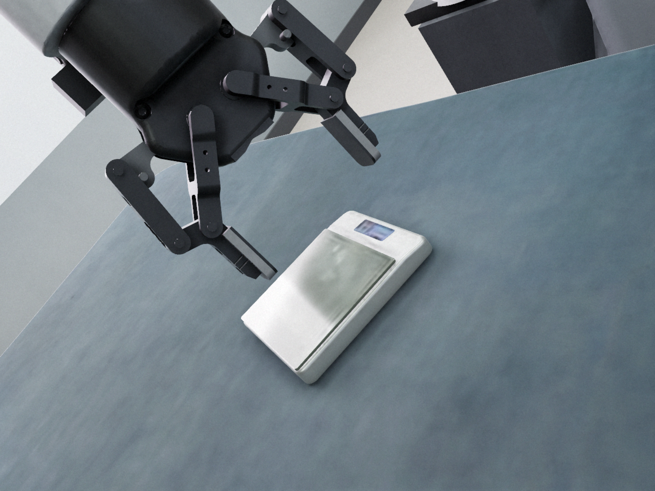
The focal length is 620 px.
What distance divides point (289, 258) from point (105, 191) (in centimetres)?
183.1

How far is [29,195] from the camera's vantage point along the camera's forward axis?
2018 millimetres

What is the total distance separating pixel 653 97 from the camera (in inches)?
16.03

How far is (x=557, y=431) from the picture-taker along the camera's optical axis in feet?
0.947

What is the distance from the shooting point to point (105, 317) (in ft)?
2.276

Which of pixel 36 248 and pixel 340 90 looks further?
pixel 36 248

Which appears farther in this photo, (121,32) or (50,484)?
(50,484)

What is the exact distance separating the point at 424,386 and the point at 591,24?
1.871 ft

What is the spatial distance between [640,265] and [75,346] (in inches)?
22.80

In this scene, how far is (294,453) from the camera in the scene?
37.9 centimetres

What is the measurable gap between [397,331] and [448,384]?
0.062 m

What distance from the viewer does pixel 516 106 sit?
0.496m

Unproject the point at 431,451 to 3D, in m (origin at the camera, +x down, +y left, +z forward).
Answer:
(0.106, -0.053, 0.322)

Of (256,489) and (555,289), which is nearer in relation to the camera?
(555,289)

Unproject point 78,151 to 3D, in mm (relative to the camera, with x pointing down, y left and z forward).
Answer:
(-322, 854, 2142)

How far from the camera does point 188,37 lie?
0.300 metres

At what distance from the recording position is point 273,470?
0.379 m
